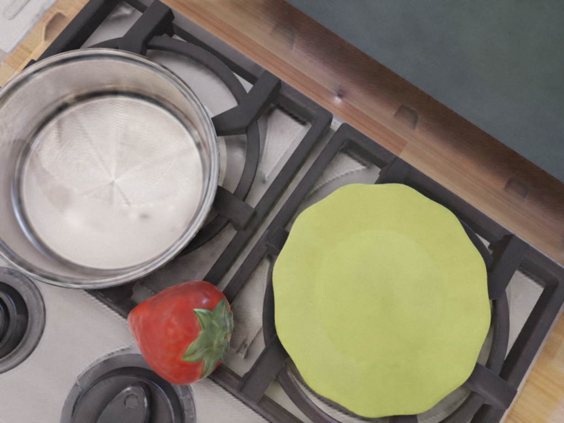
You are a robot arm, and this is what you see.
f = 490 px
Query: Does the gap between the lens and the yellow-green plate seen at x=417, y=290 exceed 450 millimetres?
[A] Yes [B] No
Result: B
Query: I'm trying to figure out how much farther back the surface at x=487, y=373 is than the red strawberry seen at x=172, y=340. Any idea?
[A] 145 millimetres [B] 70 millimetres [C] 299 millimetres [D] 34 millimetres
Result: D
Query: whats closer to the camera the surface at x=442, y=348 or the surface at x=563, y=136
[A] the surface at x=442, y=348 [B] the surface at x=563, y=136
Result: B
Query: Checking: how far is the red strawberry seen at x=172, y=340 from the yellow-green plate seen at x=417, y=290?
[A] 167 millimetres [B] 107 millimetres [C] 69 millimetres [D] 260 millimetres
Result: B
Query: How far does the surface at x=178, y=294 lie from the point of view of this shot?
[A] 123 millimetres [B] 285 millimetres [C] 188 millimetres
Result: C
